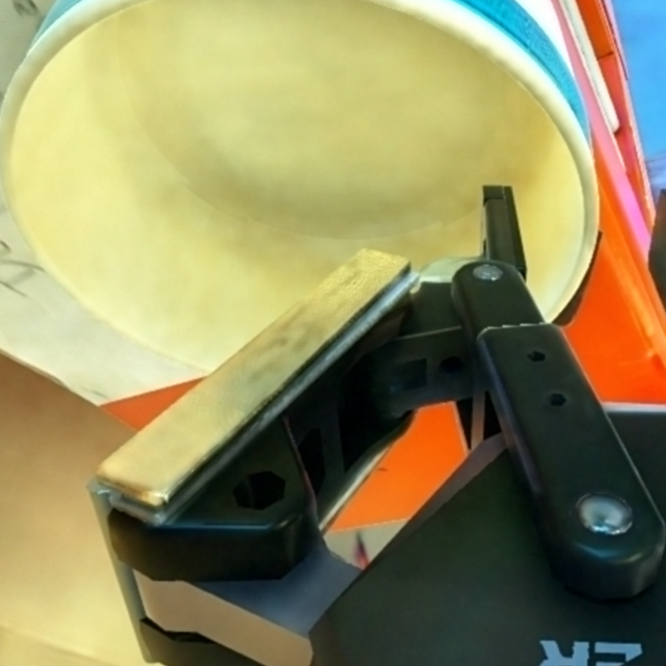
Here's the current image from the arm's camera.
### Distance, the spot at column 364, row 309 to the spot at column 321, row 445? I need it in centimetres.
roughly 2cm

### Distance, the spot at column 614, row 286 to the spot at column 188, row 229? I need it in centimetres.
roughly 15cm

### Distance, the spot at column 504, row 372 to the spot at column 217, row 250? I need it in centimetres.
roughly 15cm

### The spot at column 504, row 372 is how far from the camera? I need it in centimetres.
roughly 9cm

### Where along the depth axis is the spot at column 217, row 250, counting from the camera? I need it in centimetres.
roughly 23cm

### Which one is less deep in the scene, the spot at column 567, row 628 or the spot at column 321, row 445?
the spot at column 567, row 628

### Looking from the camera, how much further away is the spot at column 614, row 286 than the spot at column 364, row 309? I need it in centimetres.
roughly 15cm

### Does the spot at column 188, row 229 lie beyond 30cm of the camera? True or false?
false

